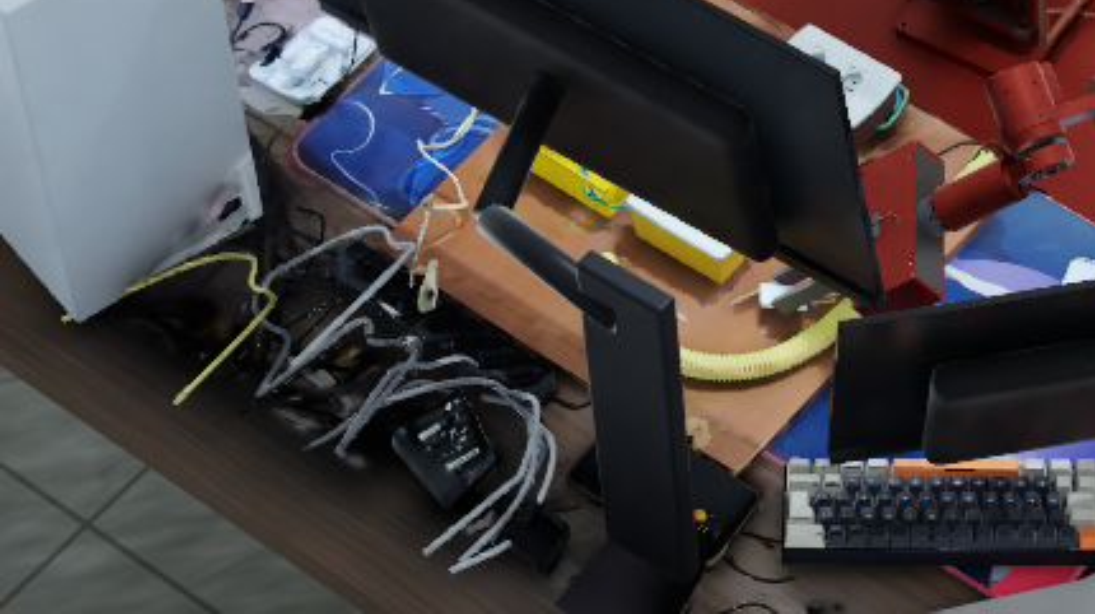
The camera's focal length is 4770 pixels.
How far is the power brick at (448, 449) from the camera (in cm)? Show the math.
Physical size ≈ 7.6 cm
Opposite edges: (415, 474), (480, 427)
Size in pixels = √((480 - 415)² + (474 - 427)²) = 80 px
Distance from the camera = focal length · physical size / size in pixels = 4770 · 7.6 / 80 = 453.1 cm
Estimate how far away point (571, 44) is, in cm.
411.6
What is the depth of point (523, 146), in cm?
412.7
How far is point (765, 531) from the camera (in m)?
4.32
